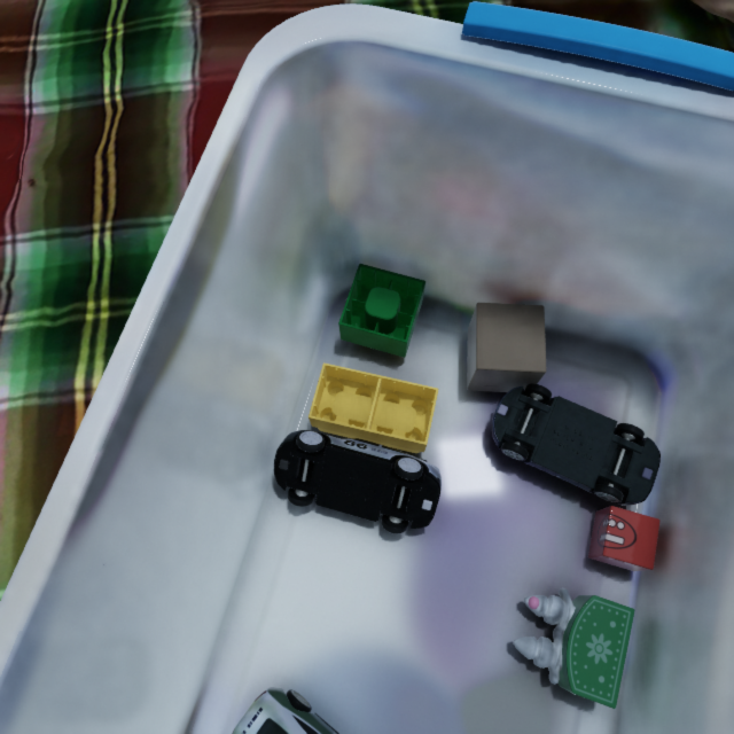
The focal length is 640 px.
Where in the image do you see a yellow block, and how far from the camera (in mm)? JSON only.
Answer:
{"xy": [408, 428], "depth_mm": 244}

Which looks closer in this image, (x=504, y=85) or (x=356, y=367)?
(x=504, y=85)

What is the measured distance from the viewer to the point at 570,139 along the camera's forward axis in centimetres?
17.1

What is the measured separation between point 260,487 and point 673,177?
167mm

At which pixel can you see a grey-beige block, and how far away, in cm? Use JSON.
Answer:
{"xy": [498, 337], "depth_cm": 23.6}

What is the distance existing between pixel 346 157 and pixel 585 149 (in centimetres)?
7.1

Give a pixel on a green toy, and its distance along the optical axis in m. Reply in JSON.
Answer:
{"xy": [569, 661], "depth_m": 0.209}

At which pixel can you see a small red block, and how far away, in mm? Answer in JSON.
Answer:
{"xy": [610, 532], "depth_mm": 222}

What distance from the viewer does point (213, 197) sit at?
0.479 feet

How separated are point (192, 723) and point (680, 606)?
16.6 centimetres

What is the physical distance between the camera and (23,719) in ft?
0.40

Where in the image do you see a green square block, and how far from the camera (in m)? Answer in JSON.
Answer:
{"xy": [385, 319], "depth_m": 0.247}

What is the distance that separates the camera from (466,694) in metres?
0.22

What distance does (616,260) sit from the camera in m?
0.21

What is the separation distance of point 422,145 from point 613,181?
55mm

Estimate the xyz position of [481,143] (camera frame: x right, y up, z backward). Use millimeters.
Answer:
(32, 63, -182)

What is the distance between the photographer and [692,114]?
15.3 centimetres

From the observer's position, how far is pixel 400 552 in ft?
0.78

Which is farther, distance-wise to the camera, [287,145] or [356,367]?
[356,367]

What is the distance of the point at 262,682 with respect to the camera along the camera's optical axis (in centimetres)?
22.4

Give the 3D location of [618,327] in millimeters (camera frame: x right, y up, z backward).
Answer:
(99, 16, -251)

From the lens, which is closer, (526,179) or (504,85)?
(504,85)

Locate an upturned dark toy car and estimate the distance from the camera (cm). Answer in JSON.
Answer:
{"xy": [578, 460], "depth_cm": 23.2}
